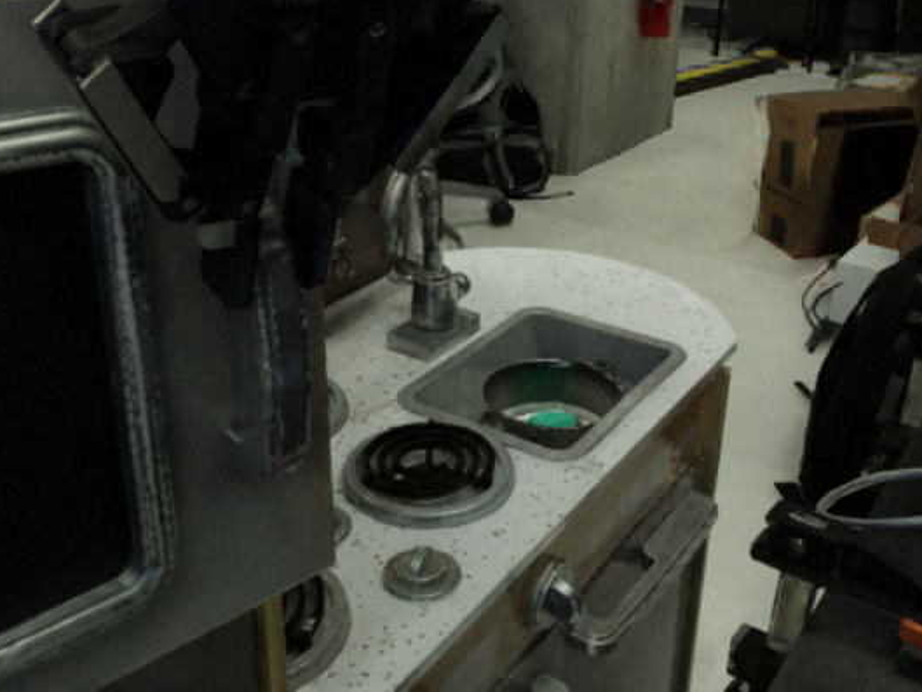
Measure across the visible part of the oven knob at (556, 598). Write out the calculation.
Physical size ≈ 3.1 cm
Edges: (537, 607), (576, 590)
Apparent size = √((576 - 537)² + (607 - 590)²) = 43 px
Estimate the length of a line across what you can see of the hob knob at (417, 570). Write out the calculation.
Physical size ≈ 3.4 cm
Edges: (397, 579), (442, 559)
Apparent size = √((442 - 397)² + (579 - 559)²) = 49 px
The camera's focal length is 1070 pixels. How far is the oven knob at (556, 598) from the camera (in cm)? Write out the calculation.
Distance = focal length × physical size / apparent size = 1070 × 3.1 / 43 = 77.1 cm
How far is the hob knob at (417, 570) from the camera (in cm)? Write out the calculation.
Distance = focal length × physical size / apparent size = 1070 × 3.4 / 49 = 74.2 cm
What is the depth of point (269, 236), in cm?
33.8
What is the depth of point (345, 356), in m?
1.020
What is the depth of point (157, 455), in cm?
35.4
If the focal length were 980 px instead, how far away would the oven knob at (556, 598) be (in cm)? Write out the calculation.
Distance = focal length × physical size / apparent size = 980 × 3.1 / 43 = 70.7 cm
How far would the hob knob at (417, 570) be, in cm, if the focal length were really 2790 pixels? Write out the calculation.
Distance = focal length × physical size / apparent size = 2790 × 3.4 / 49 = 193.6 cm
